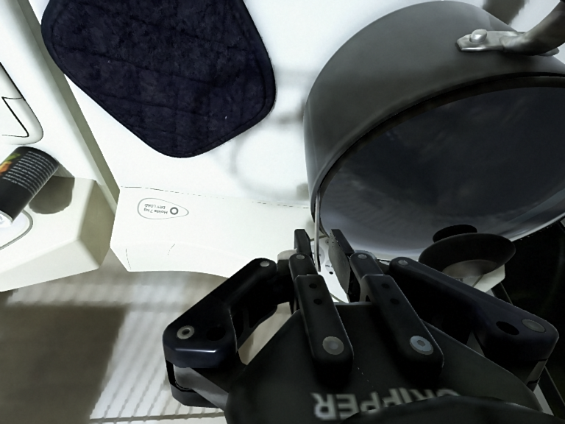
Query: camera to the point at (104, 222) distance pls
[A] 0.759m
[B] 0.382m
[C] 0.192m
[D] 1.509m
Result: B
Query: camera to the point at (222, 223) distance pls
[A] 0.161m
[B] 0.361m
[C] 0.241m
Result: B
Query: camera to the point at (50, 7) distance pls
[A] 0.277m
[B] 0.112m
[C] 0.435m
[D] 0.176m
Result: D
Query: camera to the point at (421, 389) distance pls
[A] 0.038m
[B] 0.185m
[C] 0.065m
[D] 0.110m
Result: C
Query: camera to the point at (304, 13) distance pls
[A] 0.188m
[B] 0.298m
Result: A
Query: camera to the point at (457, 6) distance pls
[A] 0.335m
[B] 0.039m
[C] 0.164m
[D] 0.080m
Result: C
